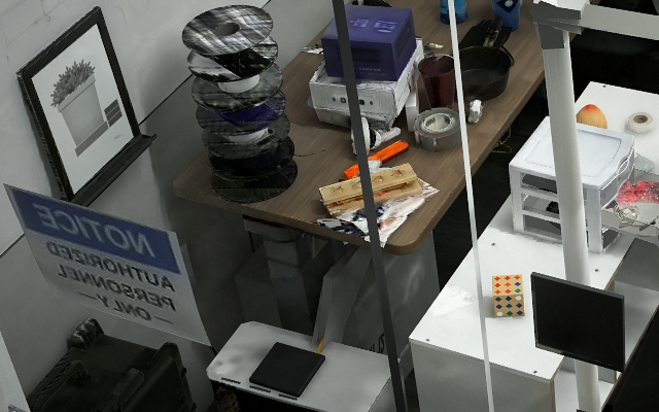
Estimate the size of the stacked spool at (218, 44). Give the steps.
Actual size ~ 17.1 cm
Endpoints: (190, 50), (269, 35)
Apparent size = sqrt((269 - 190)**2 + (50 - 35)**2) = 80 px
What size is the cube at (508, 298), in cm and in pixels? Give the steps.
Actual size ~ 8.1 cm
Endpoints: (507, 275), (509, 317)
Apparent size = sqrt((509 - 507)**2 + (317 - 275)**2) = 42 px
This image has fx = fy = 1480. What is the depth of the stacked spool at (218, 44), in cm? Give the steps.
Distance from the camera = focal length * actual size / apparent size = 1480 * 17.1 / 80 = 316.4 cm
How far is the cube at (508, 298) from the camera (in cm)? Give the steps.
Distance from the camera = focal length * actual size / apparent size = 1480 * 8.1 / 42 = 285.4 cm
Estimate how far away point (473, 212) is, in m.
1.770
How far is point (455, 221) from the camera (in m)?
4.425
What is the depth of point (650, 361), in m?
3.284
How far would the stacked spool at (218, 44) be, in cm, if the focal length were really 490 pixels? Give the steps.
Distance from the camera = focal length * actual size / apparent size = 490 * 17.1 / 80 = 104.7 cm
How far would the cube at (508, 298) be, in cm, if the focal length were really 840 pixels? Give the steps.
Distance from the camera = focal length * actual size / apparent size = 840 * 8.1 / 42 = 162.0 cm
